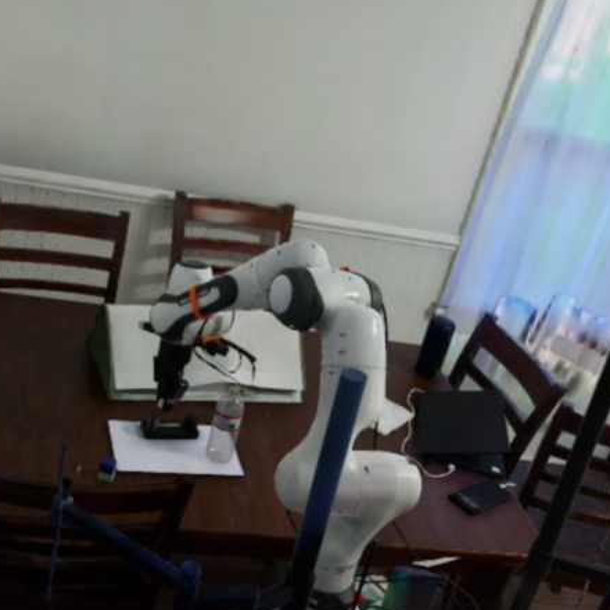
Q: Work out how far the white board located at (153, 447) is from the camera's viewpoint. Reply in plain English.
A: Measured from the camera, the white board located at (153, 447) is 2.36m away.
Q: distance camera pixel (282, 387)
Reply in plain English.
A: Along the camera's viewing axis, pixel (282, 387) is 2.66m out.
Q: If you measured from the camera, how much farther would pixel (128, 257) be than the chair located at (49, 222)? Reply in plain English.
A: The additional distance from the camera to pixel (128, 257), beyond the chair located at (49, 222), is 0.48m.
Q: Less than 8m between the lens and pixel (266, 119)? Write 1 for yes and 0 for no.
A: 1
